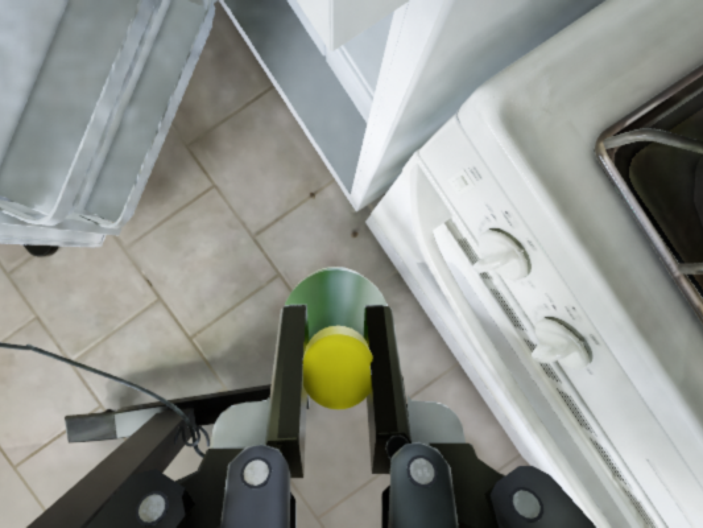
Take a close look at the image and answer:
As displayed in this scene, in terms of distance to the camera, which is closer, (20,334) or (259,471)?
(259,471)

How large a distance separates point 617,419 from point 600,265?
16.3 cm

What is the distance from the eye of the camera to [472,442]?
1.245 metres

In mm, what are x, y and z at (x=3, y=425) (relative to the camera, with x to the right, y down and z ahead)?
(-969, 449, 1191)

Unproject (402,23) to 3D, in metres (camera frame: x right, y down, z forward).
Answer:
(0.032, -0.153, 0.282)

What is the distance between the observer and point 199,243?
1.208 meters

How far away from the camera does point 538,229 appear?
0.330 meters

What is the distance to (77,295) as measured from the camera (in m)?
1.196

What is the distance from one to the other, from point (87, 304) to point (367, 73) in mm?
960

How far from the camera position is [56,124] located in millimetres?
713

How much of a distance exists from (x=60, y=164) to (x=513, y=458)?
1.286 metres

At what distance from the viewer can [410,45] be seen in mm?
291

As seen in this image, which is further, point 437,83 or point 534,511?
point 437,83

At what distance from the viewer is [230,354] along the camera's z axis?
3.985 ft

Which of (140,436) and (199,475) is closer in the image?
(199,475)

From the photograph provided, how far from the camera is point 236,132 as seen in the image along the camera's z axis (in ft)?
3.969

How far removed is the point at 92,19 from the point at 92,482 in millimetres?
758
